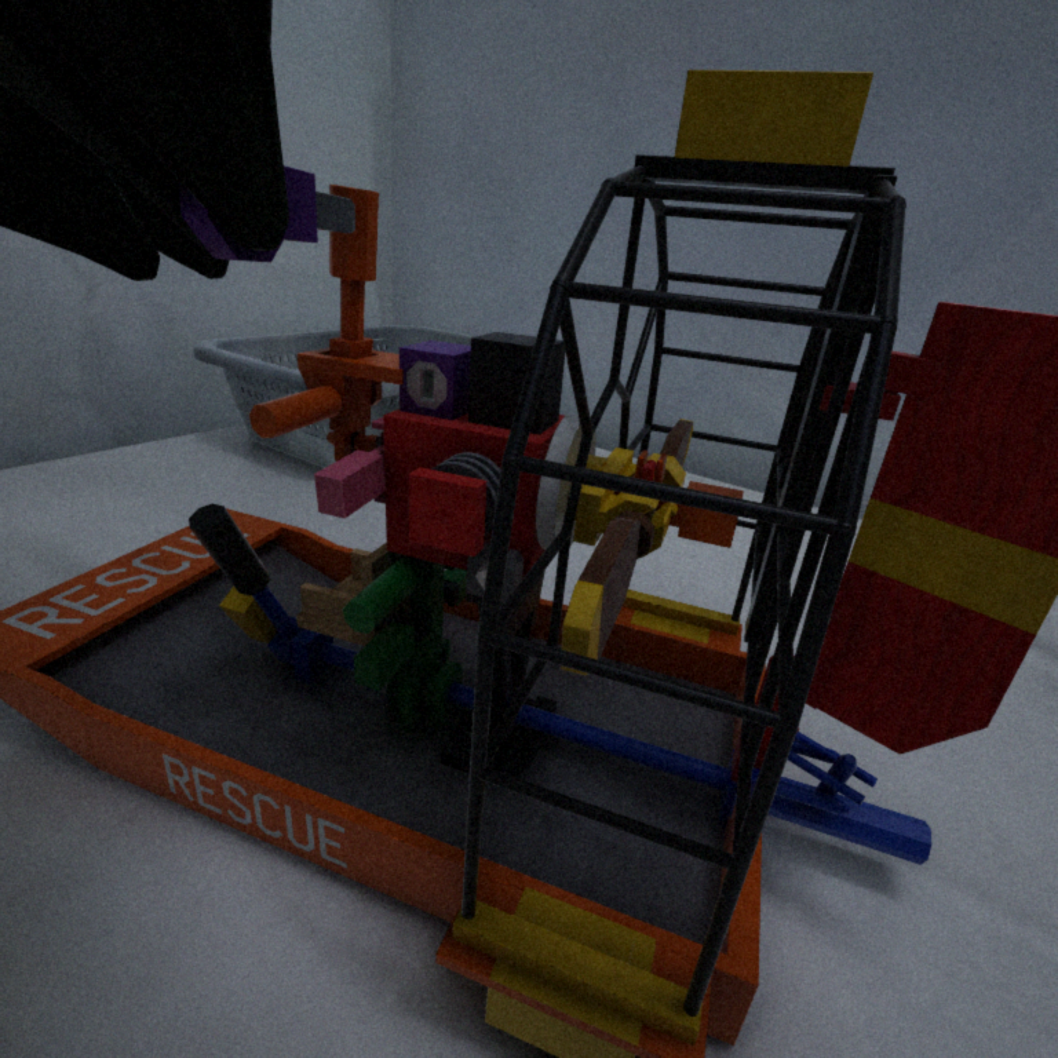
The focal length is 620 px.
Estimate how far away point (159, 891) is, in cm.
23.9
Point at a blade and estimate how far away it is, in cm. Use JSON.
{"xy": [610, 568], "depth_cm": 16.6}
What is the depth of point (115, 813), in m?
0.267
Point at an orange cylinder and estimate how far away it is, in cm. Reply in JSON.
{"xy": [324, 405], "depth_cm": 24.6}
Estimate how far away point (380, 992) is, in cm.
21.4
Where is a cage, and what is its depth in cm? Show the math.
Pixel: (805, 134)
Endpoints: (529, 972), (810, 71)
Size in the image = sqrt((810 - 529)^2 + (972 - 71)^2) = 944 px
Physical size: about 27.6 cm
Distance from the camera = focal length * physical size / size in the image = 620 * 27.6 / 944 = 18.1 cm
